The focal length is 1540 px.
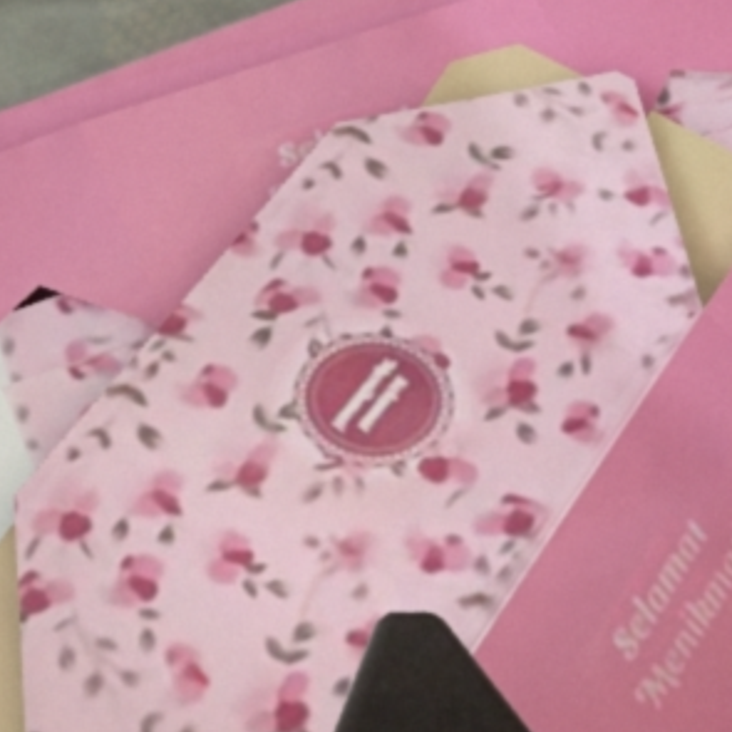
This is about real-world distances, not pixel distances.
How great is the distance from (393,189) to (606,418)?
0.091 metres

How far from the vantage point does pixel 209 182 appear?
44.3 cm

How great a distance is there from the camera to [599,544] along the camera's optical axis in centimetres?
37.6

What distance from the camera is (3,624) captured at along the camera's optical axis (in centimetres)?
37.0

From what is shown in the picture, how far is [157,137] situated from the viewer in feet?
1.467

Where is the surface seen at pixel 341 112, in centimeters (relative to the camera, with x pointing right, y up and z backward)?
(-0.7, 7.3, -45.7)

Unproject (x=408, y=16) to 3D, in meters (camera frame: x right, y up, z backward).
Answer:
(0.013, 0.106, -0.484)

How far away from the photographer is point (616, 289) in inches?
16.34

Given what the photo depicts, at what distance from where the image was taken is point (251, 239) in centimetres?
42.1

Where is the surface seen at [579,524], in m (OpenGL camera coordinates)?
(0.052, -0.039, -0.376)

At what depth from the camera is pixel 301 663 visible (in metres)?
0.351

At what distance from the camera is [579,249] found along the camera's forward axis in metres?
0.423

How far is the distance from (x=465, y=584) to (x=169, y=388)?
0.092m

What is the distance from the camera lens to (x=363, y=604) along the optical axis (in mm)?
361
